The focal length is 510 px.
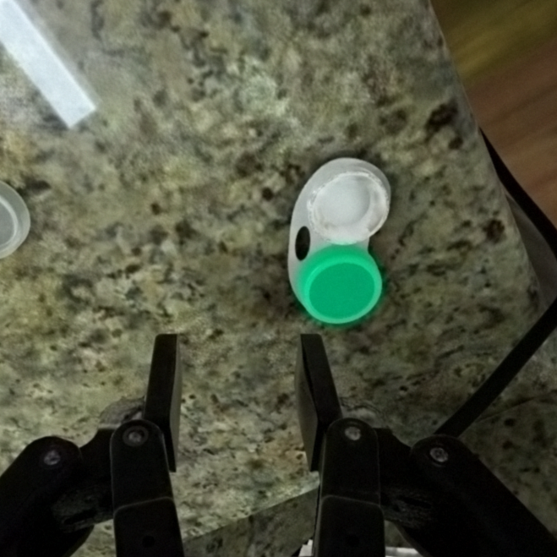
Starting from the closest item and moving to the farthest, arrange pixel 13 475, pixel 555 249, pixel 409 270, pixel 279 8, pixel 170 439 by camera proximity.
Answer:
1. pixel 13 475
2. pixel 170 439
3. pixel 279 8
4. pixel 409 270
5. pixel 555 249

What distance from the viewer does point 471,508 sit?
0.359 feet

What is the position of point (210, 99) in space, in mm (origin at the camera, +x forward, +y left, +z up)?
(173, 23, 60)

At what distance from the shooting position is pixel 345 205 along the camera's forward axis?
18.8cm

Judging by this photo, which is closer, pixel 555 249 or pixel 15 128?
pixel 15 128

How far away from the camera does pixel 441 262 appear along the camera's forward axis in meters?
0.21

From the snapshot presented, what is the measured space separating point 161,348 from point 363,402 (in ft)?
0.19

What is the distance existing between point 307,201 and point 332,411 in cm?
8.1

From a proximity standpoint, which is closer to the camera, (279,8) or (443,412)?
(279,8)

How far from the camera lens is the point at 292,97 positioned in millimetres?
176

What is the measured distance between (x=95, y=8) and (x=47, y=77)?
0.03 m

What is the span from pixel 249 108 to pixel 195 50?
25 mm

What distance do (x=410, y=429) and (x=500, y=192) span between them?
12.3 centimetres

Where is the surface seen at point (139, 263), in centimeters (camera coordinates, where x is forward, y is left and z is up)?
(20.0, 5.5, 0.6)

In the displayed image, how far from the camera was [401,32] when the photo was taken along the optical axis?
170 mm

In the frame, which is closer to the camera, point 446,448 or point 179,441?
point 446,448

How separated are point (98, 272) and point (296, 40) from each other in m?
0.11

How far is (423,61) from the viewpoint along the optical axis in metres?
0.18

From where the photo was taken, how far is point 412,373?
24.4cm

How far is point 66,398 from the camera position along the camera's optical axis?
0.759 feet

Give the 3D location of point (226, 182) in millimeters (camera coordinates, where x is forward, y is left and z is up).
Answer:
(188, 20, 35)

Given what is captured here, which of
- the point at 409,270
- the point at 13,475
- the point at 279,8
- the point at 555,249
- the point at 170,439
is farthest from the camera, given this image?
the point at 555,249

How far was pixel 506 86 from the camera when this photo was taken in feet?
3.45
